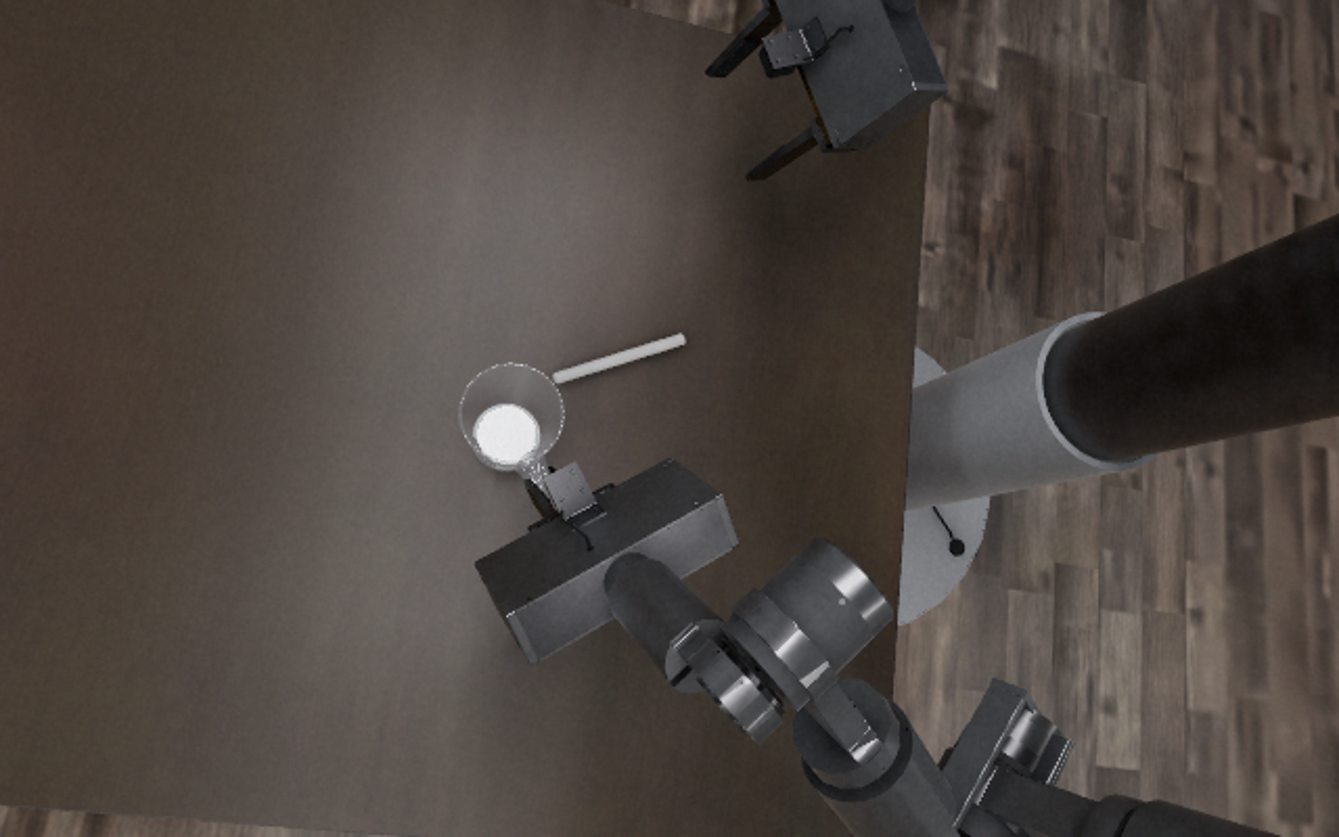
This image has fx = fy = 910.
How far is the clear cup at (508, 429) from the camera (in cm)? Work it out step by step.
True size ≈ 9.1 cm
Edge pixels: (502, 470), (519, 364)
Size in the image = √((519 - 502)² + (470 - 364)²) = 107 px
Depth = focal length · true size / size in the image = 910 · 9.1 / 107 = 77.4 cm
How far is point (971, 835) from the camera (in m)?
0.647
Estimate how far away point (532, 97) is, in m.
0.921
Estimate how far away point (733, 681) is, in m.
0.462
